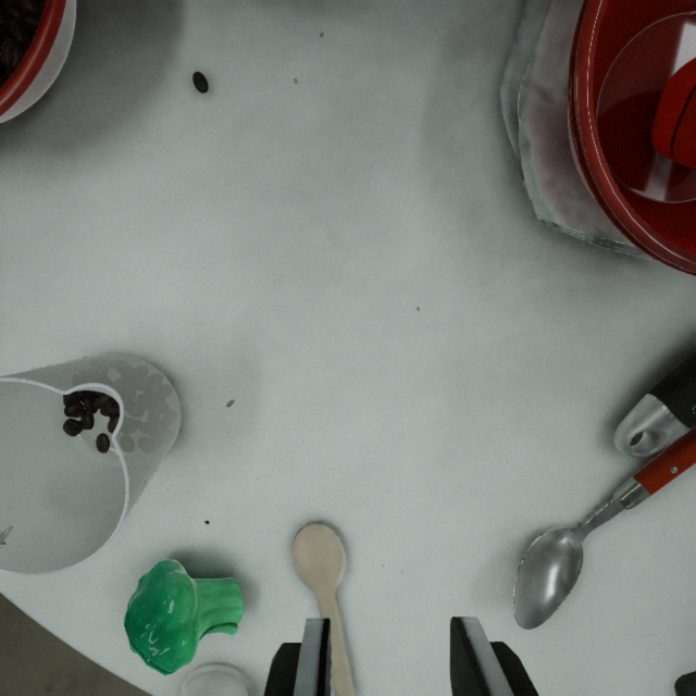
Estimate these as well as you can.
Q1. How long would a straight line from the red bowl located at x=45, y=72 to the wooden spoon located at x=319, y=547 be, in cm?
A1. 27.5 cm

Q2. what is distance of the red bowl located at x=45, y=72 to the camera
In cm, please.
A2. 18.5 cm

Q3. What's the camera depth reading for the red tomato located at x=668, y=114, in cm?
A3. 19.1 cm

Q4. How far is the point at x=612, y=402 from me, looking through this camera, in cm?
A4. 25.8 cm

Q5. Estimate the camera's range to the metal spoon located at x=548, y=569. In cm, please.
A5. 27.3 cm

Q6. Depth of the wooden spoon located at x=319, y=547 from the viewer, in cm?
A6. 26.8 cm

